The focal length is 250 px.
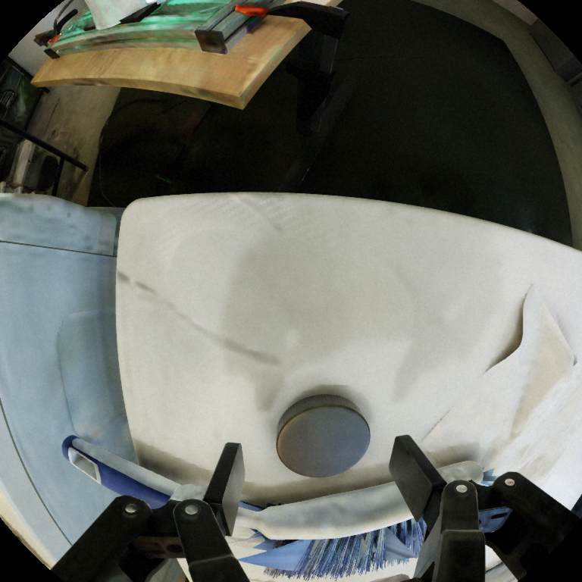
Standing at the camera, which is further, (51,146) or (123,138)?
(123,138)

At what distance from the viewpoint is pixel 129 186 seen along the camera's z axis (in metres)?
1.057

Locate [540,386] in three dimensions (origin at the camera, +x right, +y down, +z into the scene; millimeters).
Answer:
(194, 75, 119)

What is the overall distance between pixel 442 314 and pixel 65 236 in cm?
28.2

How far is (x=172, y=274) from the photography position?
123mm

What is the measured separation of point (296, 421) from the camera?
114 mm

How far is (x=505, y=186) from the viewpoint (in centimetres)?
104.5

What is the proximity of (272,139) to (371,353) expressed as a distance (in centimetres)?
119.4

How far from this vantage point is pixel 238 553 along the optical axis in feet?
0.429

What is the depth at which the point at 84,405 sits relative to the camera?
174 mm

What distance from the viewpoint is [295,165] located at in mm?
960

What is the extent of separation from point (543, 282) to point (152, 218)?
0.267 meters

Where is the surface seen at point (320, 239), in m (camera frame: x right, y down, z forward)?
(0.014, -0.025, 0.122)

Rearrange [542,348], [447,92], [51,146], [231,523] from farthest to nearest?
[447,92] → [51,146] → [542,348] → [231,523]

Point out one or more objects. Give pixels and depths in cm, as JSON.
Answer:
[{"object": "dark round cap", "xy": [330, 444], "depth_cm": 11.5}]

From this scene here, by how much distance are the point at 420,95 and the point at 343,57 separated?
506 mm

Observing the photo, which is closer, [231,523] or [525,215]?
[231,523]

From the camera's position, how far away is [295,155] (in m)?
1.050
